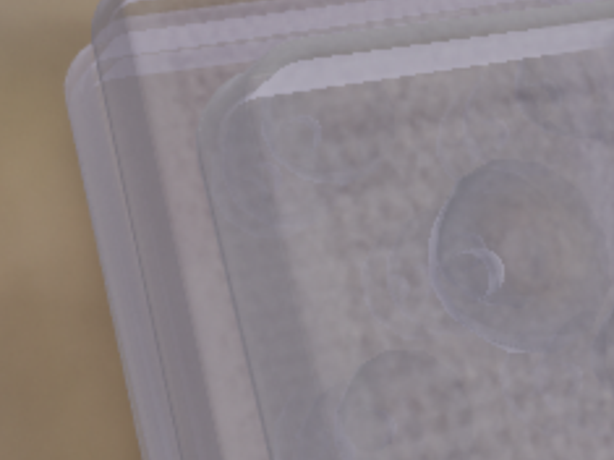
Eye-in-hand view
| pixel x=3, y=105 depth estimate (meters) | 0.201 |
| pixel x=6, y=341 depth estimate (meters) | 0.194 |
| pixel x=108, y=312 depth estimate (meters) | 0.200 |
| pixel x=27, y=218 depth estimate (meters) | 0.199 |
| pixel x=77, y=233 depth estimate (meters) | 0.201 |
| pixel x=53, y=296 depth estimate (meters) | 0.198 |
